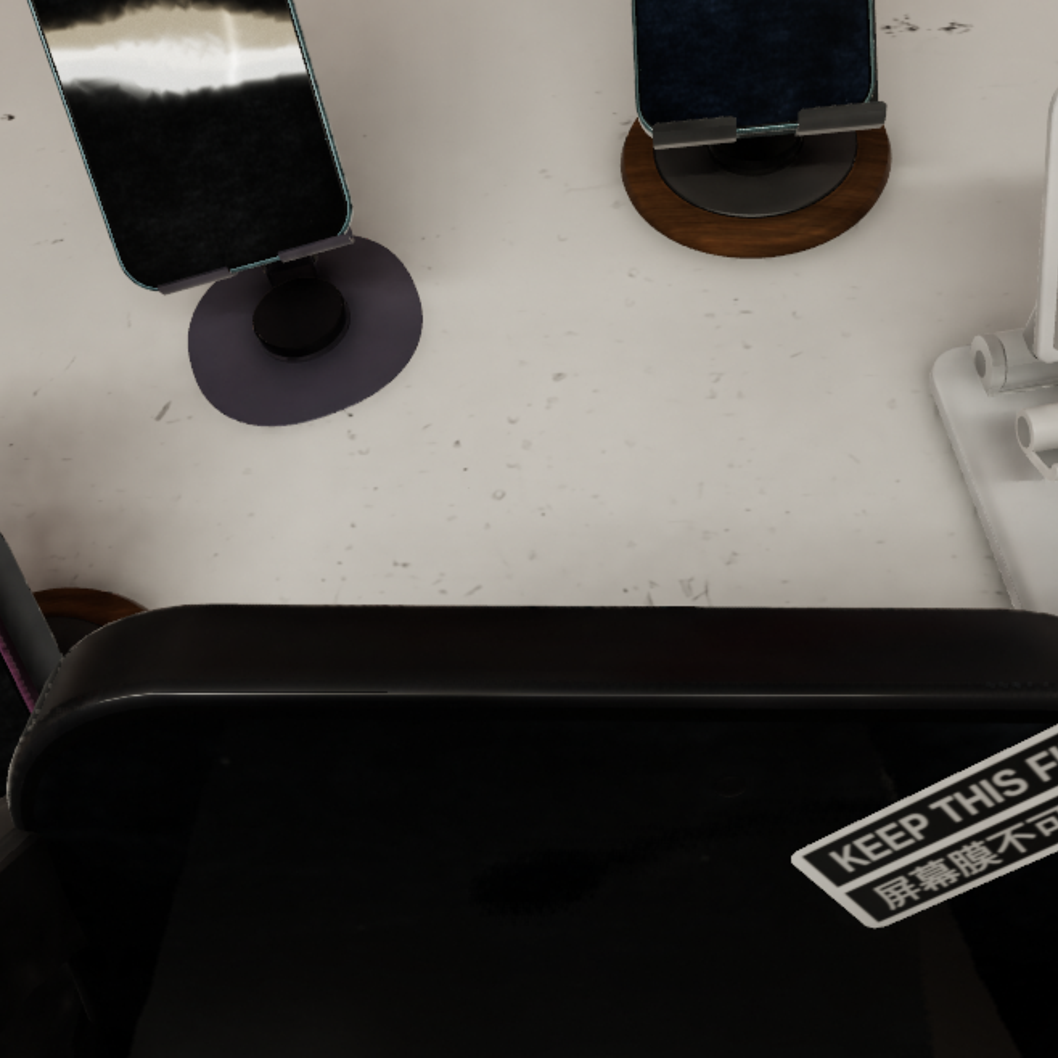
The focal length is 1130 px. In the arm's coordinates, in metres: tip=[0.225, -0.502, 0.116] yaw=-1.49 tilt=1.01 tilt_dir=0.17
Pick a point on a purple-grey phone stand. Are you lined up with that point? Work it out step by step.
Purple-grey phone stand: pixel (341, 306)
Spot straight below the gripper: (626, 977)
Error right in the image ≈ -0.090 m
Error up in the image ≈ 0.234 m
Image right, in the arm's axes = (cos(yaw), sin(yaw)) = (cos(-1.49), sin(-1.49)) = (0.081, -0.997)
Image up, in the arm's axes = (-sin(yaw), cos(yaw)) = (0.997, 0.081)
Move = error right · image right + error up · image up = -0.090 · (0.081, -0.997) + 0.234 · (0.997, 0.081) = (0.226, 0.109) m
Goal = tip + move = (0.225, -0.502) + (0.226, 0.109) = (0.451, -0.393) m
Distance to move = √(0.226² + 0.109²) = 0.251 m
Lined up (within 0.02 m)? 0.251 ≥ 0.02, so no
